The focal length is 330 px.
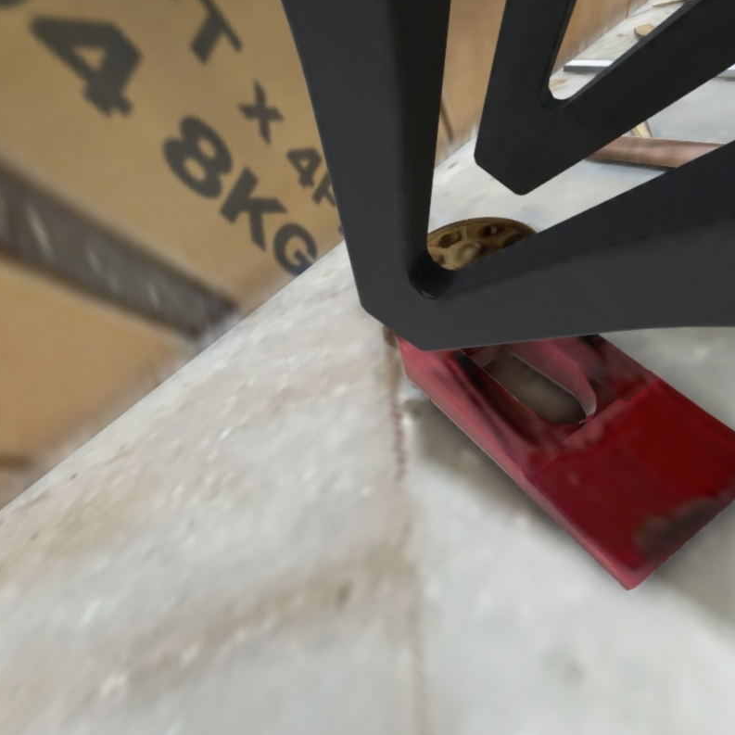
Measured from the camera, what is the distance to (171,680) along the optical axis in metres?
0.060

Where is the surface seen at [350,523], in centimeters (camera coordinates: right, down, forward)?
(-0.4, 3.7, 7.3)

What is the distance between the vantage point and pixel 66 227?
95mm

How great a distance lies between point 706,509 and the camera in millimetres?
56

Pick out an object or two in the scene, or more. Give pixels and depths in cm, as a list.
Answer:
- red lever cap (637,471): 6.1 cm

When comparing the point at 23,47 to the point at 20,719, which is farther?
the point at 23,47

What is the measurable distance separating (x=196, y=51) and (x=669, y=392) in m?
0.148

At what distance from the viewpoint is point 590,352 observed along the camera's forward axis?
0.075 metres

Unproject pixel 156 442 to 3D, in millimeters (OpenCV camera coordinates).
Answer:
(-71, 27, 106)

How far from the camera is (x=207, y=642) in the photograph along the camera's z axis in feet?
0.207

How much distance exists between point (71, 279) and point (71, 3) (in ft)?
0.202

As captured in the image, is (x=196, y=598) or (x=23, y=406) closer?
(x=196, y=598)

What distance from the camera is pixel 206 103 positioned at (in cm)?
10.8

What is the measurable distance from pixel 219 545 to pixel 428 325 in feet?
0.243

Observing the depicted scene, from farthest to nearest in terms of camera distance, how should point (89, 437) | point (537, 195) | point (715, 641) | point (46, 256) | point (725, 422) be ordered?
point (537, 195) → point (89, 437) → point (46, 256) → point (725, 422) → point (715, 641)

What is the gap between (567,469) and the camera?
0.063m

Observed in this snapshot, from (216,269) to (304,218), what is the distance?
0.043 metres

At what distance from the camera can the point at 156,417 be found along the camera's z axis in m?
0.115
